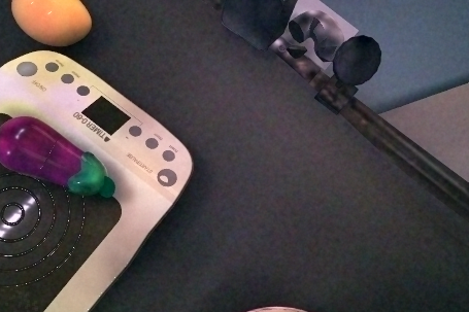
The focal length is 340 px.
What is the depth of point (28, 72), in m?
0.237
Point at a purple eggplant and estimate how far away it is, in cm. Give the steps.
Position in the image: (78, 172)
Edges: (48, 181), (64, 137)
Apparent size = √((64 - 48)² + (181 - 137)²) = 47 px
Actual size ≈ 2.8 cm
Distance from the camera = focal length × actual size / apparent size = 340 × 2.8 / 47 = 20.3 cm
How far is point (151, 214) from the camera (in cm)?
22.4
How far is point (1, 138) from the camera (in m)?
0.197
